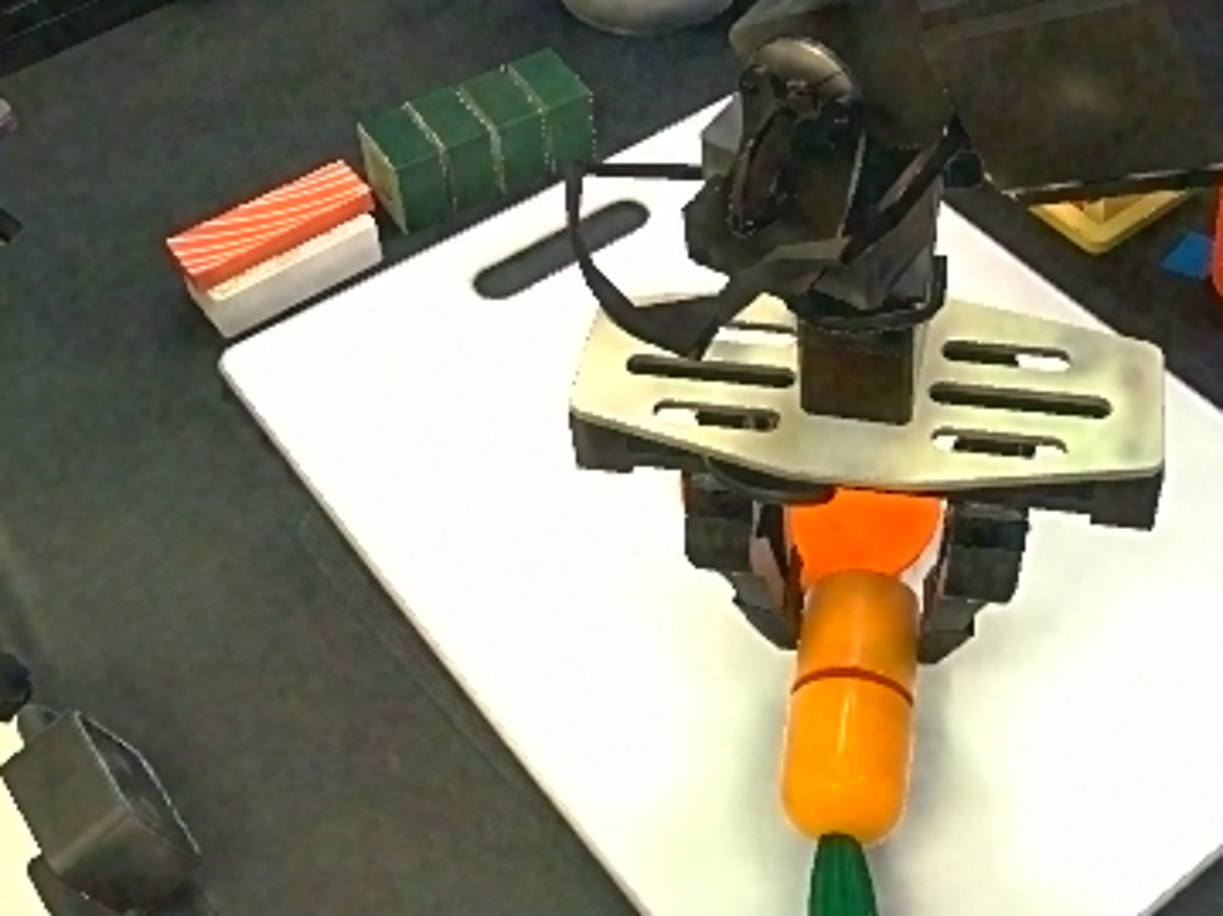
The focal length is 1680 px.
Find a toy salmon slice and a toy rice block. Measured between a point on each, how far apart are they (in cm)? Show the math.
Toy salmon slice: pixel (291, 223), depth ≈ 64.8 cm
Toy rice block: pixel (318, 267), depth ≈ 65.6 cm
Gap in the image plane ≈ 1.9 cm
Depth gap = 65.6 − 64.8 = 0.8 cm
Total distance = √(gap in the image plane² + depth gap²) = √(1.9² + 0.8²) = 2.1 cm
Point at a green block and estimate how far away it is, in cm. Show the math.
Position in the image: (383, 144)
Opposite edges: (381, 113), (429, 224)
Apparent span = √((429 − 381)² + (224 − 113)²) = 121 px
True span ≈ 4.9 cm
Depth = focal length × true span ÷ apparent span = 1680 × 4.9 ÷ 121 = 68.0 cm
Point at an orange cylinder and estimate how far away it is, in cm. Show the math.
Position in the image: (829, 784)
Opposite edges: (780, 768), (909, 781)
Apparent span = √((909 − 780)² + (781 − 768)²) = 130 px
True span ≈ 3.6 cm
Depth = focal length × true span ÷ apparent span = 1680 × 3.6 ÷ 130 = 46.5 cm
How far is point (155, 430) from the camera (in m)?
0.62
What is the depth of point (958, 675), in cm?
52.6
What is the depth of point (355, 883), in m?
0.49
